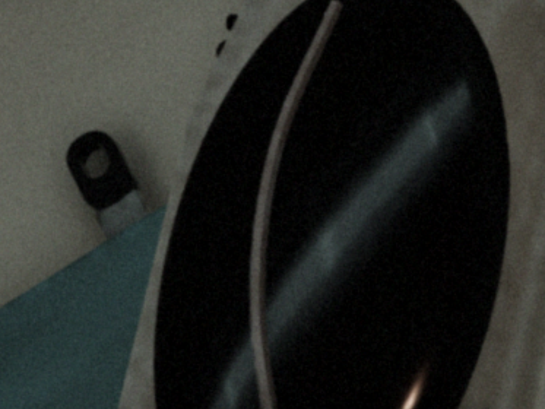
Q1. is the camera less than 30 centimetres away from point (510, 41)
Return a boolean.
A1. True

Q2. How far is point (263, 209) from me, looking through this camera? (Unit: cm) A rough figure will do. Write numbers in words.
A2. Ten centimetres

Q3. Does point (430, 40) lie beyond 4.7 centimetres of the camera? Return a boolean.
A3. True

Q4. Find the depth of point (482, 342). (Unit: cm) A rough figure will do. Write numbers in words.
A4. Ten centimetres

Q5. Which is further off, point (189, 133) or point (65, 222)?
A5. Point (65, 222)

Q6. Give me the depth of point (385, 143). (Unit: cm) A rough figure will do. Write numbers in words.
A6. Ten centimetres

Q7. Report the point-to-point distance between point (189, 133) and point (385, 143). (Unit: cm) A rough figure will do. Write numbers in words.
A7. Two centimetres

